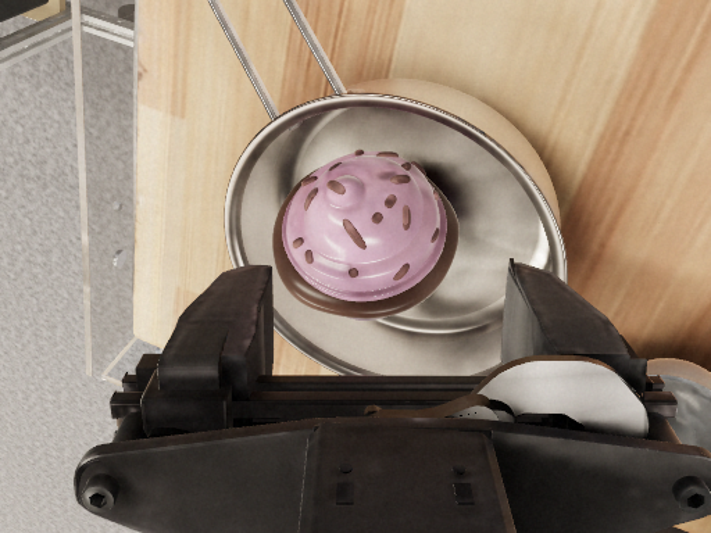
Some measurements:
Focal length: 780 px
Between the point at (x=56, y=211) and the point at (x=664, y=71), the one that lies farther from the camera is the point at (x=56, y=211).
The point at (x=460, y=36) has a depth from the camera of 0.206 metres.
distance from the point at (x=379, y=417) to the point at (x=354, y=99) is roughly 0.094 metres
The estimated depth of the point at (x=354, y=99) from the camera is 0.192 metres.
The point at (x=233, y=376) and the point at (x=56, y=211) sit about 1.103 metres from each other.
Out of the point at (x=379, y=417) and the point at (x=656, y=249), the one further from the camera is the point at (x=656, y=249).
